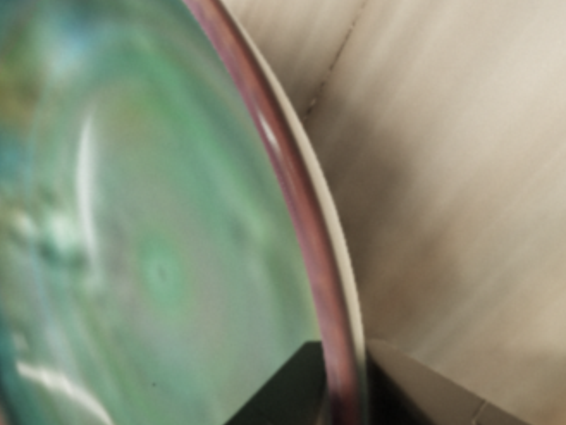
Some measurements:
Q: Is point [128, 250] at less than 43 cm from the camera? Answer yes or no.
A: yes
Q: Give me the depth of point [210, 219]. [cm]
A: 14.8 cm
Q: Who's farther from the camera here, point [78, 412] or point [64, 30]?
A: point [78, 412]
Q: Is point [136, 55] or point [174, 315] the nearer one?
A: point [136, 55]
